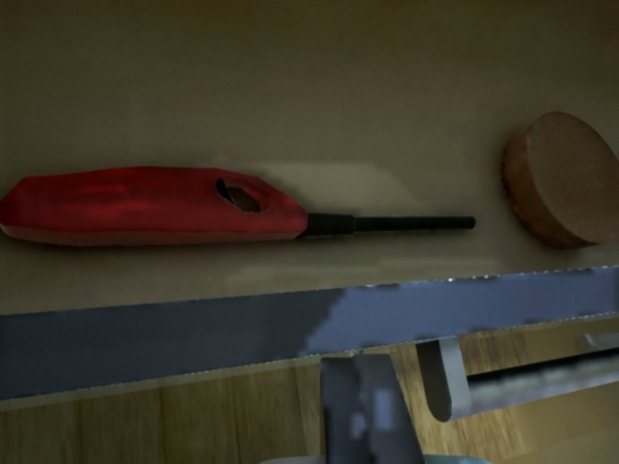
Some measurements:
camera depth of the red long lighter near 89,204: 9.0 inches
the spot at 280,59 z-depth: 13.4 inches
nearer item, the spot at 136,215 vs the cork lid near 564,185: the spot at 136,215
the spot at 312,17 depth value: 14.3 inches
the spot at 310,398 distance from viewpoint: 41.4 inches
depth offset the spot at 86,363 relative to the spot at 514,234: -10.1 inches
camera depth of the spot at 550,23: 19.5 inches
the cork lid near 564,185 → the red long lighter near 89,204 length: 12.9 inches
